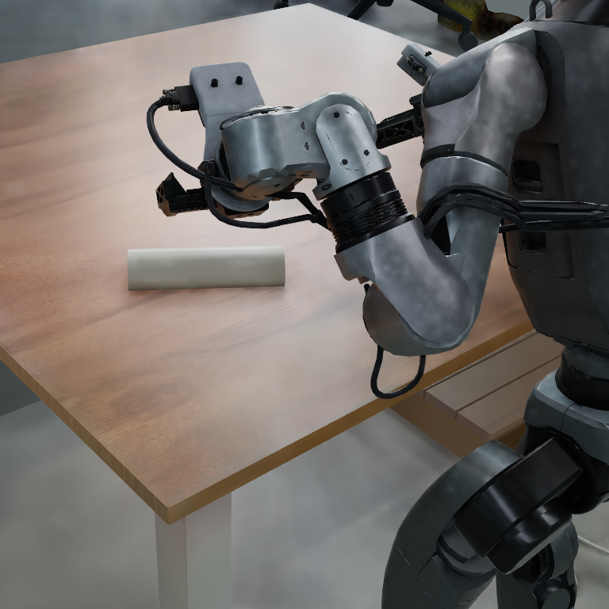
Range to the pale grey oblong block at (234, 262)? Relative to the camera, the pale grey oblong block at (234, 262) sits at a depth of 110.7 cm.
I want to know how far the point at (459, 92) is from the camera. The point at (459, 92) lies at roughly 79.7 cm from the camera.
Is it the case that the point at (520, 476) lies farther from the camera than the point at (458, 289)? yes
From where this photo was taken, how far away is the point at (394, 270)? The depth at the point at (394, 270) is 72.5 cm.
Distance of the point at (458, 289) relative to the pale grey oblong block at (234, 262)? The distance of the pale grey oblong block at (234, 262) from the point at (458, 289) is about 40.8 cm.
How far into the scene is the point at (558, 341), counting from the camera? The depth of the point at (558, 341) is 98.2 cm.
